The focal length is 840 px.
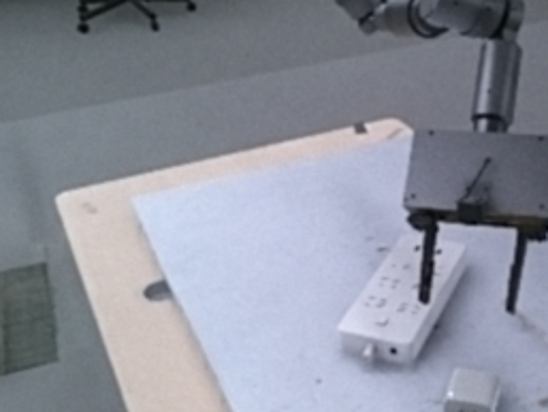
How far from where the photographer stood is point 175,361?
961 millimetres

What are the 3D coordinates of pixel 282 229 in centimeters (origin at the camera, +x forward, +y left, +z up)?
(116.4, -1.4, -3.3)

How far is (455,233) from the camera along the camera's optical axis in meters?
1.108

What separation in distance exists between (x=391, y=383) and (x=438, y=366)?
0.185ft

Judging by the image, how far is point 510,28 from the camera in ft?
2.777

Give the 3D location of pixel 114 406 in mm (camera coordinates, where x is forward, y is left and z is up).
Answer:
(1878, 342, -439)

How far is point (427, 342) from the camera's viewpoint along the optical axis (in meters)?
0.910

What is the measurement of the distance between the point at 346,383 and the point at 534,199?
0.890 feet

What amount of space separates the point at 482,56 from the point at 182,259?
19.04 inches

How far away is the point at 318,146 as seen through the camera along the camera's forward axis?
144.3 centimetres

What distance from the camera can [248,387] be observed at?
879 mm

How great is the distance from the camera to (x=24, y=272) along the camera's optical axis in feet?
7.922

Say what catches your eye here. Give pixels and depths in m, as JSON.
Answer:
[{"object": "white usb wall charger", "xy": [480, 400], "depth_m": 0.779}]

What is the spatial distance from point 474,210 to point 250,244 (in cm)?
42.9

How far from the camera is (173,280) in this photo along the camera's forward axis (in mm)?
1077
